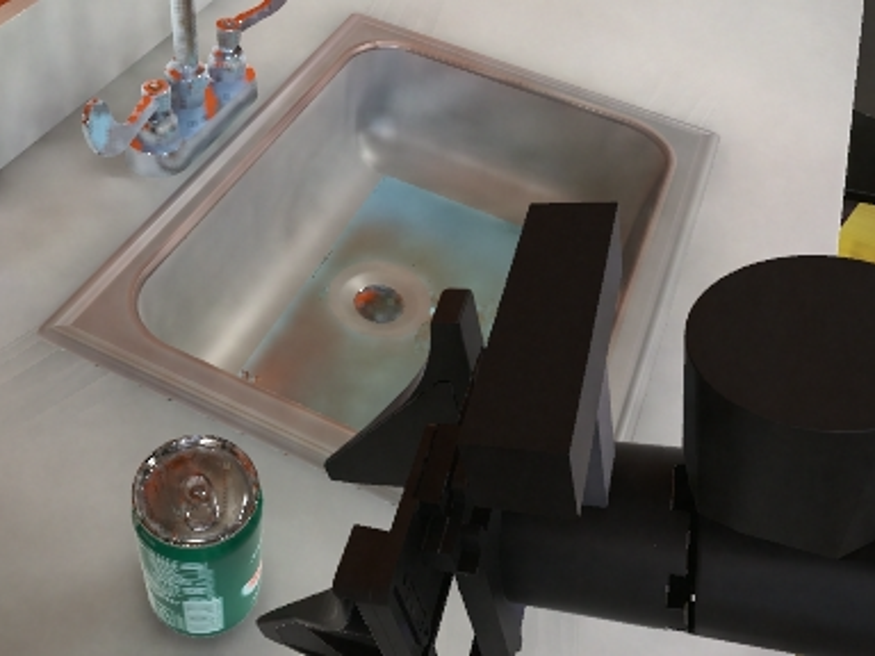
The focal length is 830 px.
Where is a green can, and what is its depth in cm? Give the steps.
Location: (208, 479)
Edges: (134, 536), (261, 536)
Apparent span = 261 - 134 = 127 px
True span: about 5.4 cm
Distance from the camera = focal length * true span / apparent span = 830 * 5.4 / 127 = 35.3 cm
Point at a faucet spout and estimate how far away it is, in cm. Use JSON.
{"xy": [185, 44], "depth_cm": 62.1}
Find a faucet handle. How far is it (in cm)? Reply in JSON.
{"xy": [105, 142], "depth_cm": 53.7}
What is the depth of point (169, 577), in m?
0.358
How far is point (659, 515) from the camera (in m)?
0.240
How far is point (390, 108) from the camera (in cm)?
84.3
